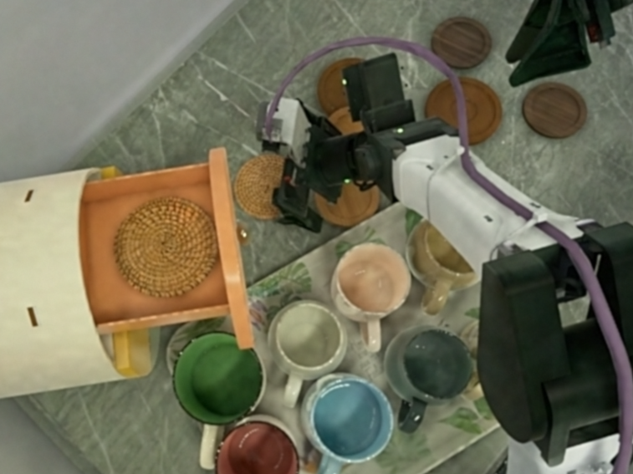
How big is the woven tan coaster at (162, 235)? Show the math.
Physical size ≈ 10.8 cm
Opposite edges: (121, 274), (211, 220)
Size in the image = √((211 − 121)² + (274 − 220)²) = 105 px
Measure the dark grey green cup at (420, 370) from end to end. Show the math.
Physical size ≈ 9.9 cm
Opposite edges: (395, 391), (461, 339)
Size in the image = √((461 − 395)² + (391 − 339)²) = 84 px
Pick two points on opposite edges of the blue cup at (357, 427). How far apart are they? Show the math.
Physical size ≈ 9.9 cm
Opposite edges: (308, 438), (392, 420)
Size in the image = √((392 − 308)² + (438 − 420)²) = 86 px
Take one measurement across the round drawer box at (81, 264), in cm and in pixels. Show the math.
Physical size ≈ 21.6 cm
Opposite edges: (67, 172), (100, 382)
Size in the image = √((100 − 67)² + (382 − 172)²) = 213 px
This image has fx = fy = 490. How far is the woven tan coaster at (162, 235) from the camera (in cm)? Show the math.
Distance = focal length × physical size ÷ size in the image = 490 × 10.8 ÷ 105 = 50.4 cm
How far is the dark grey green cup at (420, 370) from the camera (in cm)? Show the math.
Distance = focal length × physical size ÷ size in the image = 490 × 9.9 ÷ 84 = 57.8 cm
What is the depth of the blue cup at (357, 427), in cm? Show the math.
Distance = focal length × physical size ÷ size in the image = 490 × 9.9 ÷ 86 = 56.4 cm
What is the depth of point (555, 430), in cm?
30.1
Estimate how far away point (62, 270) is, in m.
0.44
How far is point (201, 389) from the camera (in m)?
0.64
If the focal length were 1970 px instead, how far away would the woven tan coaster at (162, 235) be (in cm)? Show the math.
Distance = focal length × physical size ÷ size in the image = 1970 × 10.8 ÷ 105 = 202.6 cm
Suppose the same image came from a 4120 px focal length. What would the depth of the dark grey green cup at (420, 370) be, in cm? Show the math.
Distance = focal length × physical size ÷ size in the image = 4120 × 9.9 ÷ 84 = 485.6 cm
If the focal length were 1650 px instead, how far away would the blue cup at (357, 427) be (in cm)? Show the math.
Distance = focal length × physical size ÷ size in the image = 1650 × 9.9 ÷ 86 = 189.9 cm
